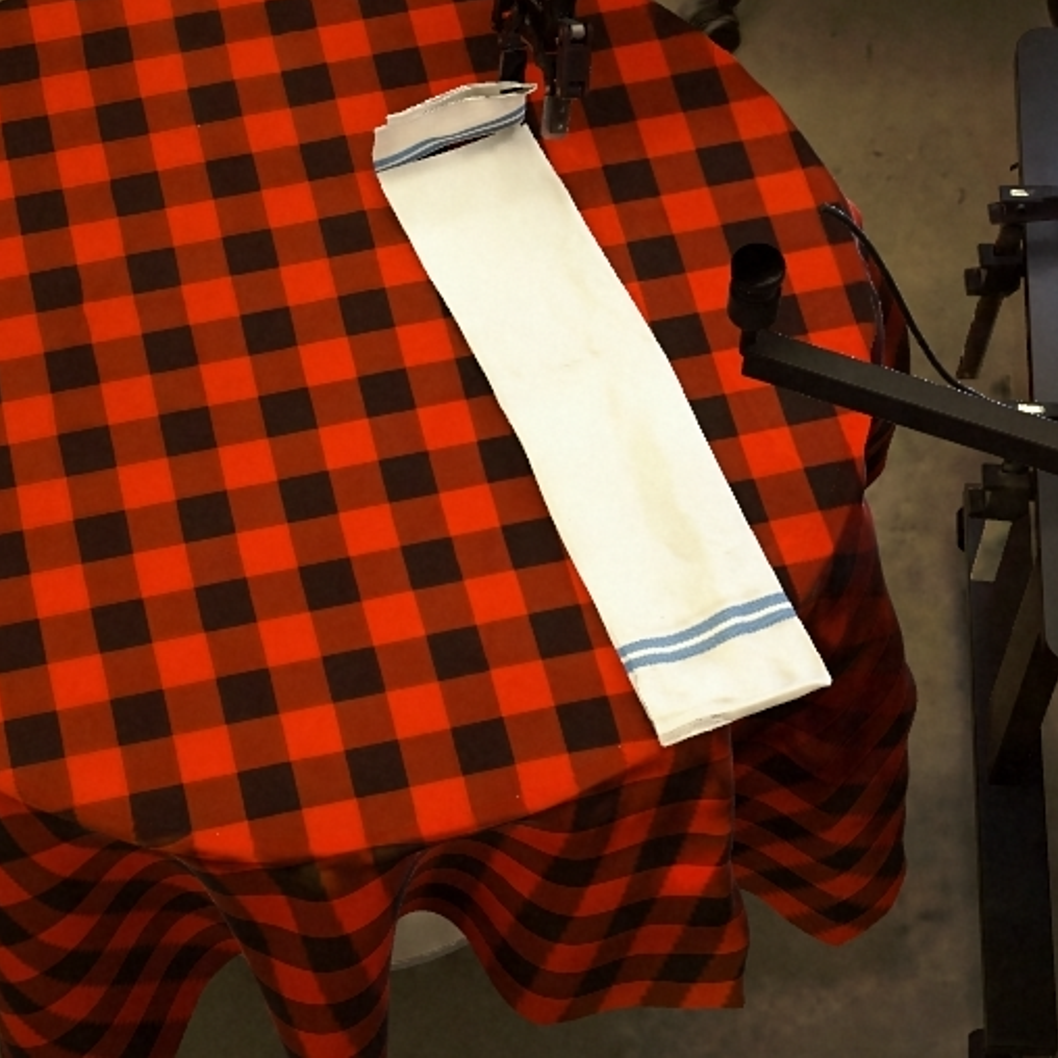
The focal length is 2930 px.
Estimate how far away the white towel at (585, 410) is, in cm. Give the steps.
Physical size ≈ 14.0 cm
Edges: (521, 443), (672, 368)
Size in the image = sqrt((672 - 521)^2 + (443 - 368)^2) = 169 px
Depth = focal length * physical size / size in the image = 2930 * 14.0 / 169 = 242.7 cm
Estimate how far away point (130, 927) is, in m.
2.38
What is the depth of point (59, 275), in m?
2.41
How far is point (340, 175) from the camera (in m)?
2.46
